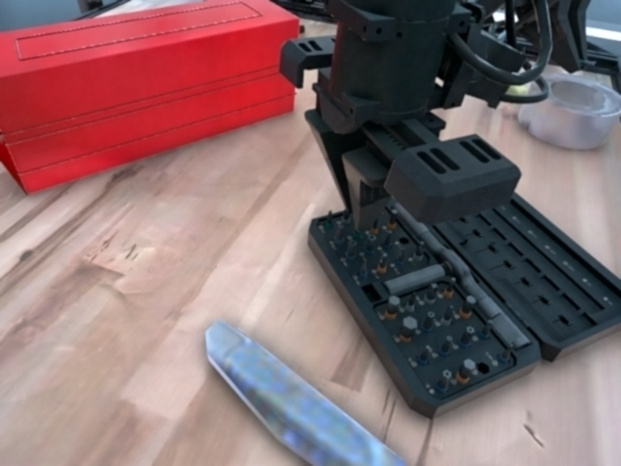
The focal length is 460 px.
- What's the z-distance of the point at (51, 434) from the camera?
[A] 13.3 cm
[B] 44.8 cm
[C] 7.3 cm
[D] 24.4 cm
- D
- What's the z-distance of the point at (273, 124) from the camera?
[A] 72.8 cm
[B] 48.4 cm
- B
- What's the z-distance of the point at (21, 143) from the camera?
[A] 35.3 cm
[B] 22.1 cm
[C] 13.8 cm
[D] 56.3 cm
- A
- What's the z-distance of the point at (357, 353) from the camera?
[A] 13.1 cm
[B] 28.9 cm
- B
- What's the z-distance of the point at (365, 271) from the camera?
[A] 112.4 cm
[B] 16.1 cm
[C] 30.8 cm
[D] 58.9 cm
- C
- What's the z-distance of the point at (265, 407) from the camera?
[A] 16.2 cm
[B] 24.4 cm
[C] 36.7 cm
[D] 55.2 cm
- B
